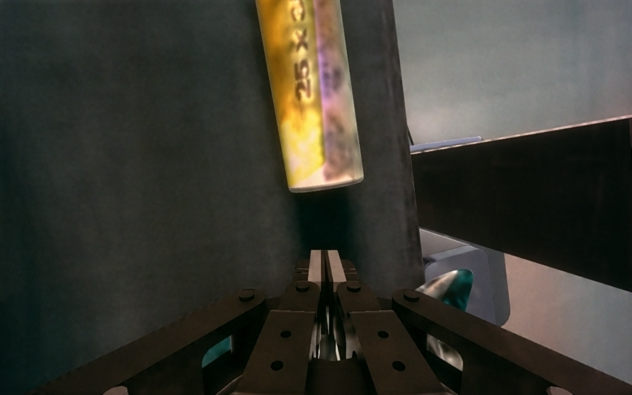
Which object lies further away from the lens, the surface at (621, 247) or the surface at (40, 2)? -> The surface at (621, 247).
Does the surface at (167, 108) lie beyond 6.7 cm of the camera? -> Yep.
By how much does the camera's distance to the surface at (545, 16) exceed its distance to the surface at (252, 57) in centimeters? -> 88.4 cm.
How far does the surface at (259, 199) lie from the point of view of this shot in centimeters? -> 14.0 cm.
How far from the camera would you say the surface at (386, 212) is in centimeters? -> 15.5 cm.
What is the Euclidean distance between the surface at (40, 2) and the surface at (386, 212) in centimeters? -> 19.7 cm.
Can you estimate how far the surface at (167, 108) is from the surface at (545, 16) in centimeters? -> 149.1 cm.
